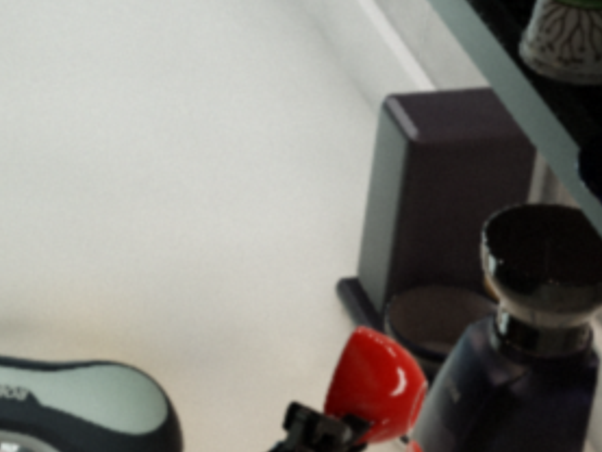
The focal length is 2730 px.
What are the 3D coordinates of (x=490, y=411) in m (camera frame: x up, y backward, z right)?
(-0.176, -2.609, 0.179)

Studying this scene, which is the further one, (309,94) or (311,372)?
(309,94)

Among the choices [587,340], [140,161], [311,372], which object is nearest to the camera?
[587,340]

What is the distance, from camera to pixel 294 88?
3.416 metres

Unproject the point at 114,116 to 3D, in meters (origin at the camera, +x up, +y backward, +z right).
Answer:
(0.133, -3.313, -0.227)

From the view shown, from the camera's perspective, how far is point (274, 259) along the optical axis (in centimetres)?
308.3

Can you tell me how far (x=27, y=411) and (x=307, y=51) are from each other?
172.4cm

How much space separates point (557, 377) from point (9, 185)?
2.695 feet

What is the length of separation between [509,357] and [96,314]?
543mm

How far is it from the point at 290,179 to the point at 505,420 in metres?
0.694

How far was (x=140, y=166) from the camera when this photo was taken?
10.570 ft

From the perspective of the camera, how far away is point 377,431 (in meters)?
2.122

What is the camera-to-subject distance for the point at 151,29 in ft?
11.503

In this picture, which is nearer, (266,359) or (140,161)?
(266,359)

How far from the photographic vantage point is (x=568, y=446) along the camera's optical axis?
2656mm

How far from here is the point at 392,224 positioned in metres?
2.894

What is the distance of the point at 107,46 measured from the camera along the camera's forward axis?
11.339ft

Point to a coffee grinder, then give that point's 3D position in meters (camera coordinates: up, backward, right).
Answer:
[522,437], at (-0.203, -2.631, 0.212)
